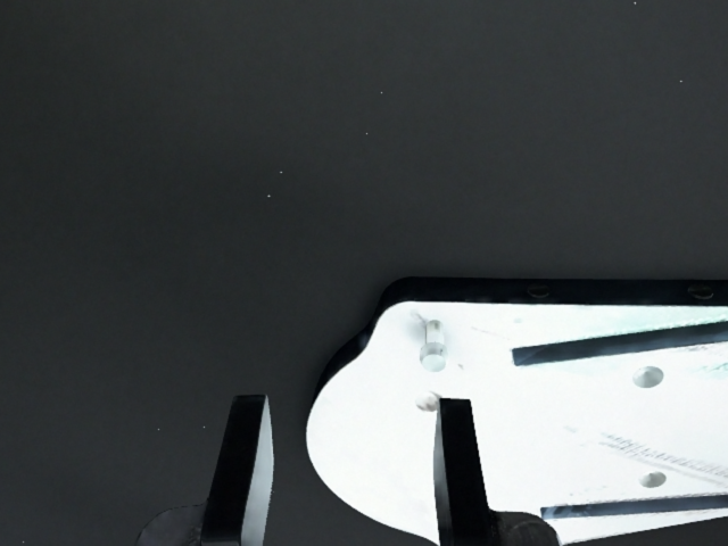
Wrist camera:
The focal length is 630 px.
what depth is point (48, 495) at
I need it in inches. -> 16.2 inches from the camera.
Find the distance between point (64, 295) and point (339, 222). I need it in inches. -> About 5.9 inches.
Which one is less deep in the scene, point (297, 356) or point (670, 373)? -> point (670, 373)
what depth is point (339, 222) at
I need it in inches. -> It's 10.9 inches away.
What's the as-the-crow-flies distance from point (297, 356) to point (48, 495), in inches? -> It's about 8.8 inches.
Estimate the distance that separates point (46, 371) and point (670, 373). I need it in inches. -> Around 12.6 inches, point to point.
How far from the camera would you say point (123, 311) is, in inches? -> Roughly 12.5 inches.
